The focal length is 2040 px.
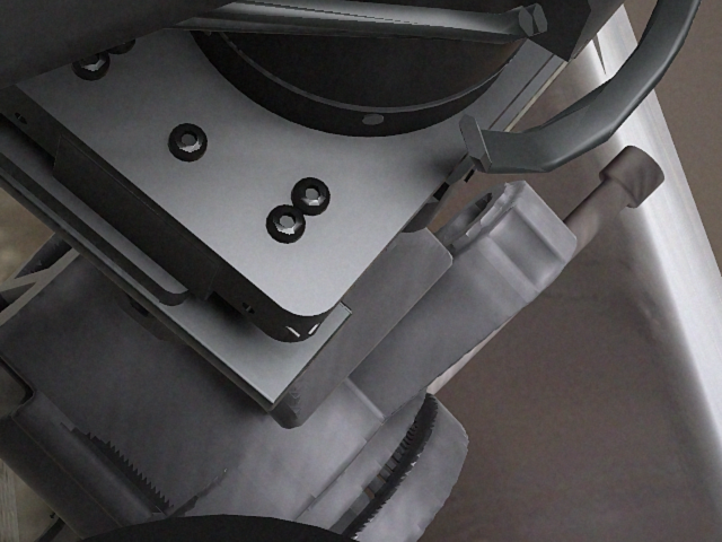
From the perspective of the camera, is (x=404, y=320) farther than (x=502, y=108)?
Yes

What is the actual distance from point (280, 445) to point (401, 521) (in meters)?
0.037

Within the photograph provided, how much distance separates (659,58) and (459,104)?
32 mm

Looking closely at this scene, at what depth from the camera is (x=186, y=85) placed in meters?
0.306

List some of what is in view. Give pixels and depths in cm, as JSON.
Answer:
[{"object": "long bolt", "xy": [606, 201], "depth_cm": 55.3}]

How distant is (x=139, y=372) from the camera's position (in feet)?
1.412

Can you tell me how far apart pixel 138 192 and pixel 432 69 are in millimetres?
47

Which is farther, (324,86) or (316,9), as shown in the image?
(324,86)

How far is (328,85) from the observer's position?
294 mm

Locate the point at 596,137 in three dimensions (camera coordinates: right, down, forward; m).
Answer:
(0.036, -0.020, 0.310)

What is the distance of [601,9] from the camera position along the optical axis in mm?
281

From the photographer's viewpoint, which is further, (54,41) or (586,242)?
(586,242)

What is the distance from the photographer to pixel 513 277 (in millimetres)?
435

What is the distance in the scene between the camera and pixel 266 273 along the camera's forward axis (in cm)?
29.9

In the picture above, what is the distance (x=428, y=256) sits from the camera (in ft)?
1.349

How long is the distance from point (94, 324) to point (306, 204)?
0.136m

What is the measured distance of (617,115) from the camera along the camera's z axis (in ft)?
1.022

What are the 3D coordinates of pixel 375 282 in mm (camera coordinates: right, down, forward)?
(3, 2, 401)
